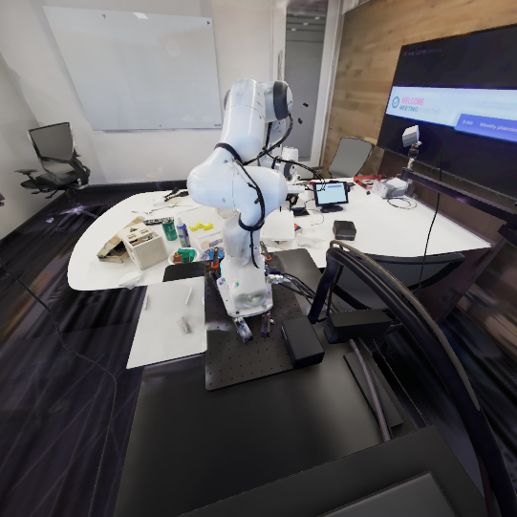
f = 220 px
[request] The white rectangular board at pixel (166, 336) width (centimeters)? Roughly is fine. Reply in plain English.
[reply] Looks like 20 cm.
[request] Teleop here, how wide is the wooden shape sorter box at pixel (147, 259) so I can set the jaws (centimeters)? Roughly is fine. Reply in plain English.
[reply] I'd estimate 18 cm.
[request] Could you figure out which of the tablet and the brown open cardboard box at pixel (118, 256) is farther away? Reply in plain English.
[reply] It's the tablet.
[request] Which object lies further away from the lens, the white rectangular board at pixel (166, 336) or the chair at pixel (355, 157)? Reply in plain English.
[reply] That's the chair.
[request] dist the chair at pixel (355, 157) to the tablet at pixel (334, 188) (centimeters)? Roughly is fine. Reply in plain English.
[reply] I'd say 121 cm.
